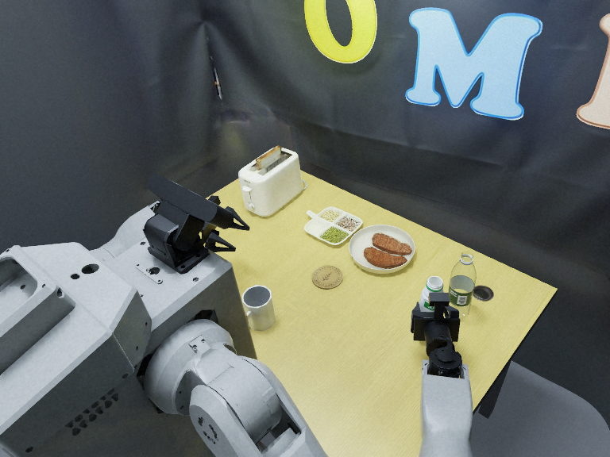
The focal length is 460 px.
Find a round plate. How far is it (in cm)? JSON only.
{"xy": [356, 242], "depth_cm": 151.7}
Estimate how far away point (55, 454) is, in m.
0.61
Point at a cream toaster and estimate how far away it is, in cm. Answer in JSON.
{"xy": [255, 182], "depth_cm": 156.6}
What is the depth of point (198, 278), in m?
0.73
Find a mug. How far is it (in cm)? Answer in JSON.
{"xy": [260, 301], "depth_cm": 131.8}
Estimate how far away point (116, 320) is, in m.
0.57
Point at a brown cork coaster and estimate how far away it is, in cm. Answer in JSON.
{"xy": [329, 276], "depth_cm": 141.6}
